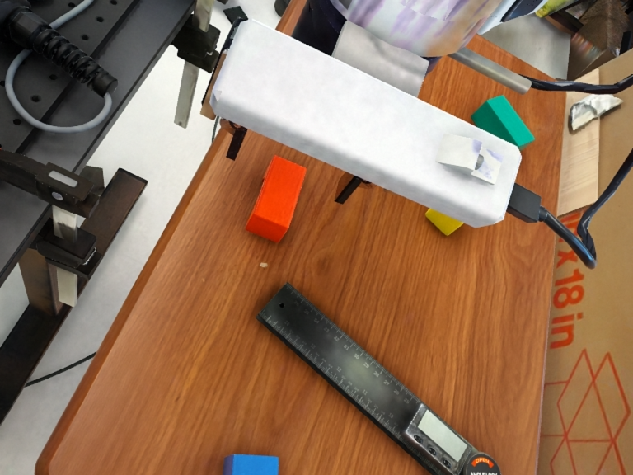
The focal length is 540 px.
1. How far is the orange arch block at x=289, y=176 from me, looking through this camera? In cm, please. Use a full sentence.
The depth of the orange arch block at x=289, y=176 is 43.3cm.
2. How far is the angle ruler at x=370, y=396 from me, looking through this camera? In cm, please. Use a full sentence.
The depth of the angle ruler at x=370, y=396 is 39.9cm.
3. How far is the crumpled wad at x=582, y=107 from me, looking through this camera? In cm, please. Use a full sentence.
The depth of the crumpled wad at x=582, y=107 is 64.7cm.
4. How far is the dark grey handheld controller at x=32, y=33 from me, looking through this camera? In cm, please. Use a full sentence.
The depth of the dark grey handheld controller at x=32, y=33 is 40.9cm.
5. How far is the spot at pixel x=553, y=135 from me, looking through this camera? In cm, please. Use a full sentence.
The depth of the spot at pixel x=553, y=135 is 62.7cm.
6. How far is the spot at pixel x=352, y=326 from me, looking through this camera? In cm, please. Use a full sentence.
The depth of the spot at pixel x=352, y=326 is 43.0cm.
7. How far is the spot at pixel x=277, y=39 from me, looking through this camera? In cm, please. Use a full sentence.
Seen from the camera, the spot at pixel x=277, y=39 lies at a depth of 21.5cm.
